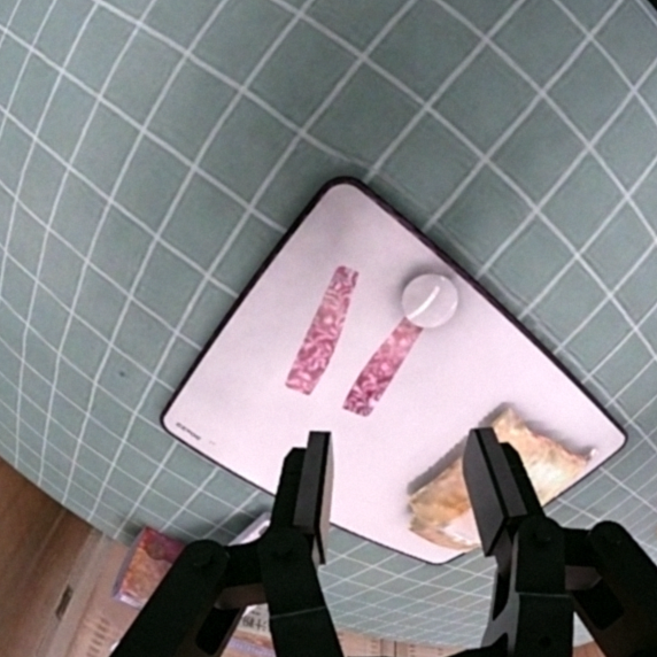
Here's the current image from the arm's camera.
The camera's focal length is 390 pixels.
Give me the range from the camera to the mottled pink strip seen at 342,292. Give it in centimetres.
Answer: approximately 20.1 cm
Work out how far the round white disc seen at 437,295 is from the mottled pink strip seen at 342,292. Give it in centimetres.
Answer: approximately 4.9 cm
The round white disc seen at 437,295 vs the surface at 425,530, which is nearer the lens?
Answer: the round white disc seen at 437,295
Could you work out the distance between the surface at 318,37 and the surface at 87,99 in centimetres?
Answer: approximately 13.9 cm
The surface at 318,37 — depth in centimetres?
Answer: approximately 14.7 cm
Give me the depth of the surface at 473,115. Give it in centimetres.
Answer: approximately 15.7 cm
Looking at this photo, is the surface at 546,361 or the surface at 149,109 farther from where the picture was taken?
Answer: the surface at 546,361
